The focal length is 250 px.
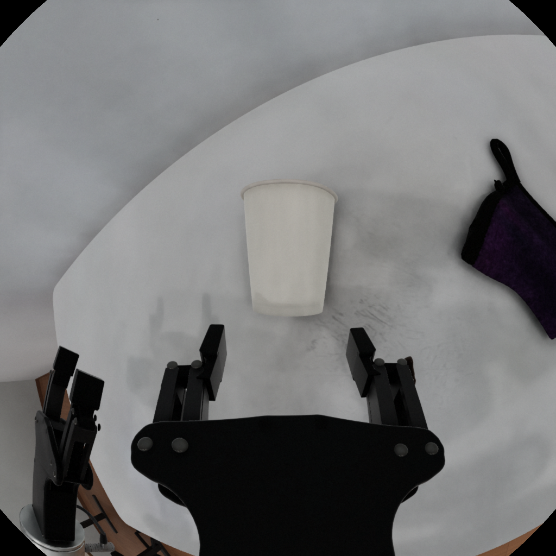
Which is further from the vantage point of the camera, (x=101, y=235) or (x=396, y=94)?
(x=101, y=235)

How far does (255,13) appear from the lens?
0.448ft

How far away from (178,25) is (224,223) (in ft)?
0.683

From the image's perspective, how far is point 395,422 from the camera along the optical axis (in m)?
0.066

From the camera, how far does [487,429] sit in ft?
0.415

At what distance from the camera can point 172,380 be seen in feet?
0.272

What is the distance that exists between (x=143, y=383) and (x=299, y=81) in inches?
16.72

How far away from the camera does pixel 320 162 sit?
207 mm

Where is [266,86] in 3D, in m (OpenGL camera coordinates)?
(-0.013, 0.225, -0.232)

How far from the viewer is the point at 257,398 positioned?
20.7 centimetres

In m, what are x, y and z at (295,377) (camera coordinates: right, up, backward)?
(0.015, -0.083, -0.196)

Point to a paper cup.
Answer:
(284, 266)

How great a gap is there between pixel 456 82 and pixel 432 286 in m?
0.225

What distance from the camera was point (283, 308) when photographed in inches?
6.02

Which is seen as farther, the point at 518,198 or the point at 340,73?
the point at 340,73

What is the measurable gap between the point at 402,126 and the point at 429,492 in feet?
1.099

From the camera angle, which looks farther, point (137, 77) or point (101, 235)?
point (101, 235)

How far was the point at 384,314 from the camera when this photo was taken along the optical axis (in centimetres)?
17.5
